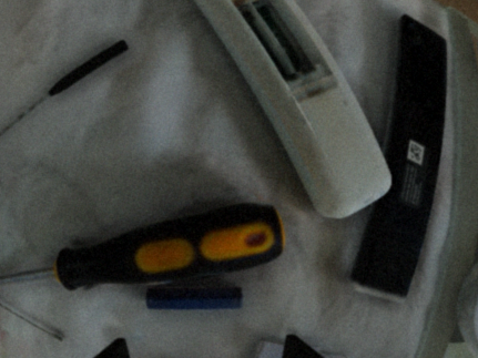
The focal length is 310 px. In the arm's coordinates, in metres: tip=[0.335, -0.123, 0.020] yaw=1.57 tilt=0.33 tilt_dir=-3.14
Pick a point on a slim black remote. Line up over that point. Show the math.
Slim black remote: pixel (425, 118)
Where the gripper would land: (205, 316)
Offset right in the picture ≈ 0.118 m
Offset up in the picture ≈ 0.097 m
Picture right, in the arm's axes = (cos(yaw), sin(yaw)) = (cos(1.57), sin(1.57)) = (0.001, 1.000)
Picture up, in the arm's axes = (-sin(yaw), cos(yaw)) = (-1.000, 0.001)
Move = offset right · picture right + offset up · picture up = 0.118 · (0.001, 1.000) + 0.097 · (-1.000, 0.001) = (-0.097, 0.118) m
New position = tip + move = (0.335, -0.123) + (-0.097, 0.118) = (0.238, -0.005) m
Distance to move = √((-0.097)² + 0.118²) = 0.153 m
Lined up to begin with (within 0.02 m)? 0.153 ≥ 0.02, so no
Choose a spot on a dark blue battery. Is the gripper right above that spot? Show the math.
Dark blue battery: pixel (202, 297)
Where the gripper would land: (205, 316)
Offset right in the picture ≈ -0.002 m
Offset up in the picture ≈ 0.013 m
Picture right, in the arm's axes = (cos(yaw), sin(yaw)) = (cos(1.57), sin(1.57)) = (0.001, 1.000)
Picture up, in the arm's axes = (-sin(yaw), cos(yaw)) = (-1.000, 0.001)
Move = offset right · picture right + offset up · picture up = -0.002 · (0.001, 1.000) + 0.013 · (-1.000, 0.001) = (-0.013, -0.002) m
New position = tip + move = (0.335, -0.123) + (-0.013, -0.002) = (0.322, -0.125) m
Distance to move = √((-0.013)² + (-0.002)²) = 0.013 m
Lined up (within 0.02 m)? 0.013 < 0.02, so yes
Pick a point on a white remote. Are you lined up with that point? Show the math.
White remote: pixel (338, 152)
Where the gripper would land: (205, 316)
Offset right in the picture ≈ 0.056 m
Offset up in the picture ≈ 0.073 m
Picture right, in the arm's axes = (cos(yaw), sin(yaw)) = (cos(1.57), sin(1.57)) = (0.001, 1.000)
Picture up, in the arm's axes = (-sin(yaw), cos(yaw)) = (-1.000, 0.001)
Move = offset right · picture right + offset up · picture up = 0.056 · (0.001, 1.000) + 0.073 · (-1.000, 0.001) = (-0.073, 0.056) m
New position = tip + move = (0.335, -0.123) + (-0.073, 0.056) = (0.262, -0.067) m
Distance to move = √((-0.073)² + 0.056²) = 0.092 m
Lined up (within 0.02 m)? 0.092 ≥ 0.02, so no
